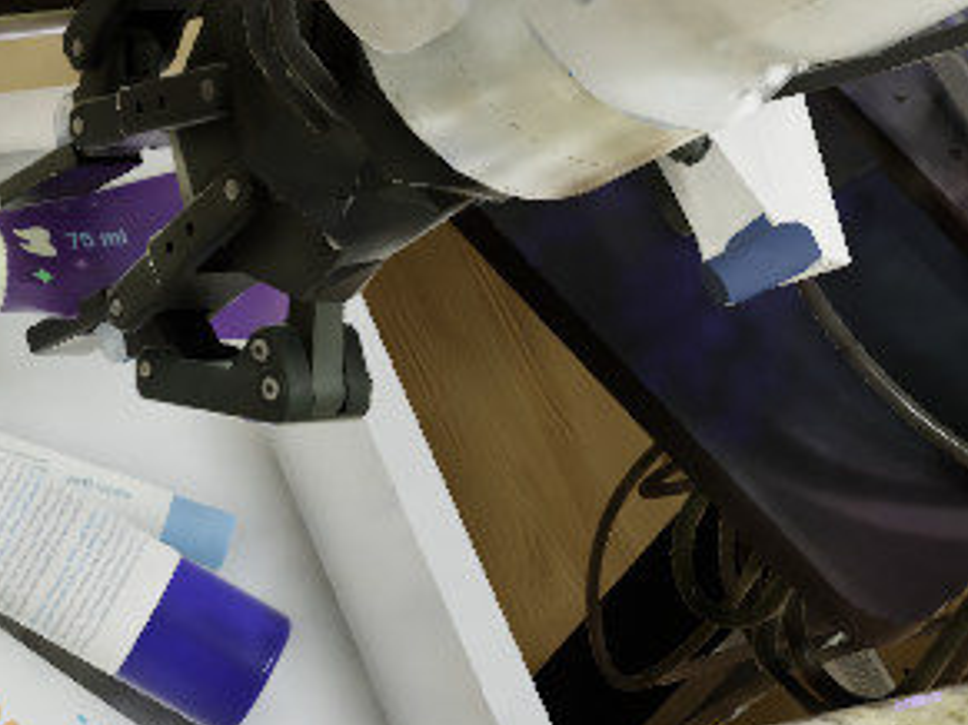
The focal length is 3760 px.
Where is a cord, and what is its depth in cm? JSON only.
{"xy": [963, 450], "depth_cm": 113.4}
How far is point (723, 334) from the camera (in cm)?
115.5
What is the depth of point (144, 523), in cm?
103.7
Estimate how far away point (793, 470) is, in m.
1.133
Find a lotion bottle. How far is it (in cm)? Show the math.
Position in the image: (74, 547)
Endpoints: (38, 631), (107, 512)
Size in pixels = √((107 − 38)² + (631 − 512)²) = 138 px
Real size ≈ 3.7 cm
Depth = focal length × real size / size in pixels = 3760 × 3.7 / 138 = 100.8 cm
